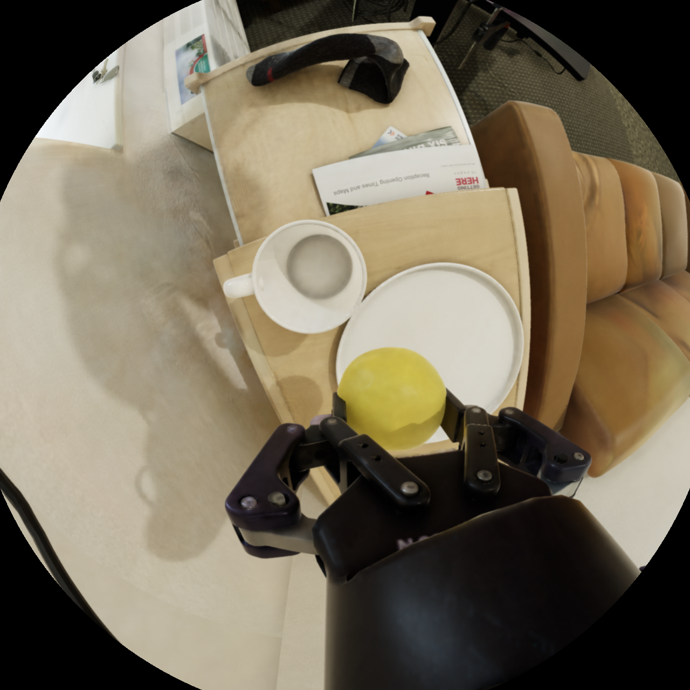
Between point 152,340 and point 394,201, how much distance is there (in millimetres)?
341

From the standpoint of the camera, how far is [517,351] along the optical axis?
317mm

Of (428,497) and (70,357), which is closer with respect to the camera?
(428,497)

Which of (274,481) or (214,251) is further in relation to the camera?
(214,251)

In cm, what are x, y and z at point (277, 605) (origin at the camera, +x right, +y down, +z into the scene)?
(-12.7, 48.7, 29.3)

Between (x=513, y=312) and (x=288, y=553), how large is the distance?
1.163 feet

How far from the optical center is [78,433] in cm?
13.3

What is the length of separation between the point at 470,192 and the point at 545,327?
0.28m

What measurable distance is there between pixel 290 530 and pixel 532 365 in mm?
540

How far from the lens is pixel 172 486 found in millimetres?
229

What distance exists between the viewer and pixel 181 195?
35.0 centimetres

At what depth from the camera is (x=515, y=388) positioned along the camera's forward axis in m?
0.35

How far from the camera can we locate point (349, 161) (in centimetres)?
26.0

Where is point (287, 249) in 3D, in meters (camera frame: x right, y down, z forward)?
(-0.060, -0.100, 0.252)

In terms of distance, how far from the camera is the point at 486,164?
1.222ft

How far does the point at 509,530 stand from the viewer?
2.9cm

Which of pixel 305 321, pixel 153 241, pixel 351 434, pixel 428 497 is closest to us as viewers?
pixel 428 497
